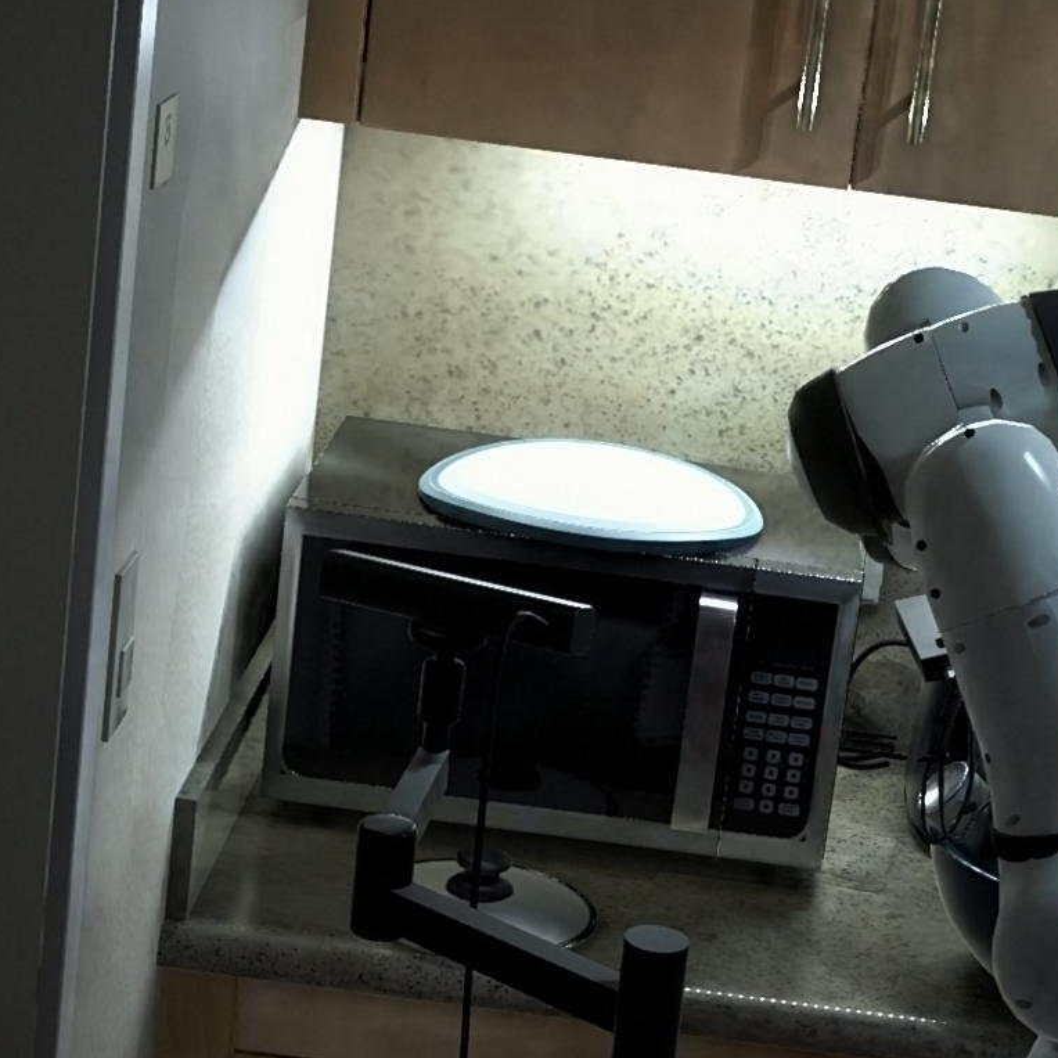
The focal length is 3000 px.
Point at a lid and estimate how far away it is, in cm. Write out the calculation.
Position in the image: (615, 514)
Edges: (423, 473), (761, 515)
Size in pixels = sqrt((761 - 423)**2 + (515 - 473)**2) = 341 px
Physical size ~ 29.3 cm
Distance from the camera = focal length * physical size / size in pixels = 3000 * 29.3 / 341 = 257.8 cm
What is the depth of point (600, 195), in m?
2.783
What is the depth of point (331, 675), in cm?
248.9
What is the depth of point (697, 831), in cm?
248.8
